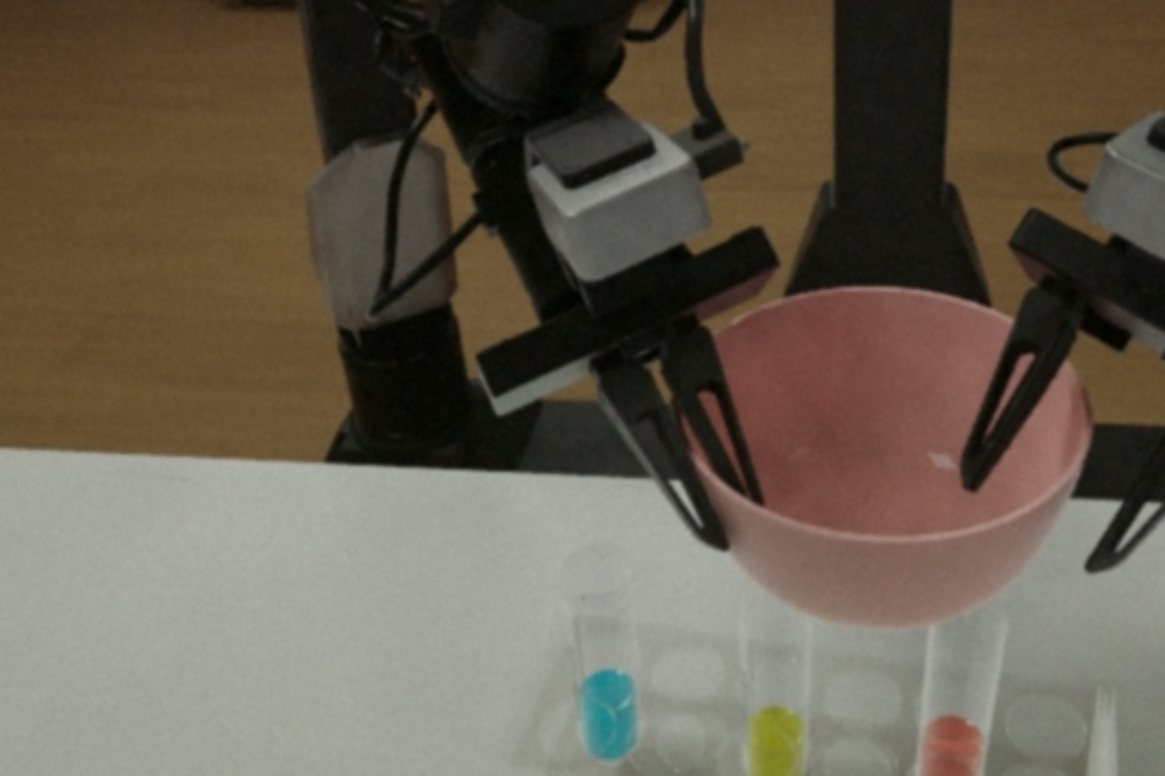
How long do you think the test tube @ column 603, row 640 is?
0.059 m
What's the test tube @ column 603, row 640's width?
0.028 m
How far does the test tube @ column 603, row 640 lie from the point of view of this shot?
0.523 m
